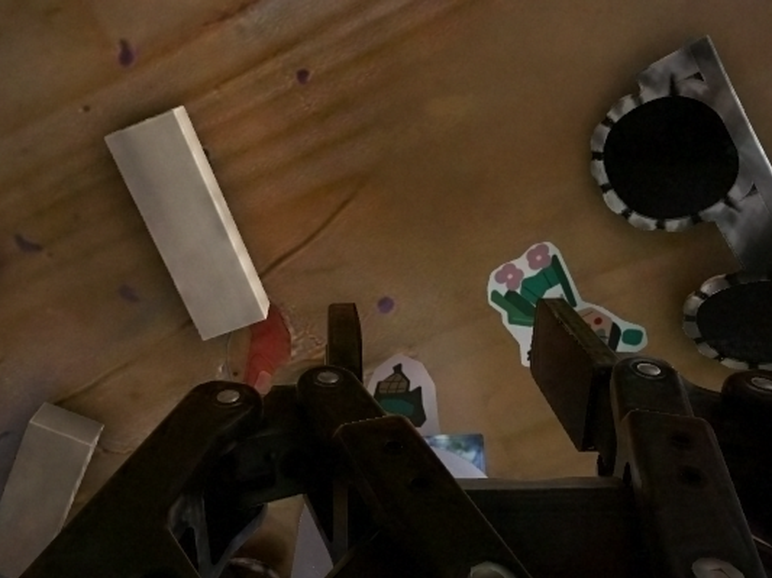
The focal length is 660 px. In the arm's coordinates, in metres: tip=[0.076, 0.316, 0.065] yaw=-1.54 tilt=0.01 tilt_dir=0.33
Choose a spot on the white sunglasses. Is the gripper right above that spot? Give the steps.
White sunglasses: pixel (694, 145)
Where the gripper would land: (410, 252)
Offset right in the image ≈ 0.083 m
Offset up in the image ≈ 0.040 m
Image right, in the arm's axes = (cos(yaw), sin(yaw)) = (cos(-1.54), sin(-1.54)) = (0.031, -1.000)
Image up, in the arm's axes = (-sin(yaw), cos(yaw)) = (1.000, 0.031)
Move = offset right · image right + offset up · image up = 0.083 · (0.031, -1.000) + 0.040 · (1.000, 0.031) = (0.043, -0.082) m
Goal = tip + move = (0.076, 0.316) + (0.043, -0.082) = (0.119, 0.234) m
Distance to move = √(0.043² + (-0.082)²) = 0.093 m
Lined up (within 0.02 m)? 0.093 ≥ 0.02, so no
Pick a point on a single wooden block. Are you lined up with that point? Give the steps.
Single wooden block: pixel (45, 478)
Where the gripper would land: (410, 252)
Offset right in the image ≈ -0.138 m
Offset up in the image ≈ -0.083 m
Image right, in the arm's axes = (cos(yaw), sin(yaw)) = (cos(-1.54), sin(-1.54)) = (0.031, -1.000)
Image up, in the arm's axes = (-sin(yaw), cos(yaw)) = (1.000, 0.031)
Move = offset right · image right + offset up · image up = -0.138 · (0.031, -1.000) + (-0.083) · (1.000, 0.031) = (-0.087, 0.135) m
Goal = tip + move = (0.076, 0.316) + (-0.087, 0.135) = (-0.011, 0.451) m
Distance to move = √((-0.087)² + 0.135²) = 0.161 m
Lined up (within 0.02 m)? 0.161 ≥ 0.02, so no
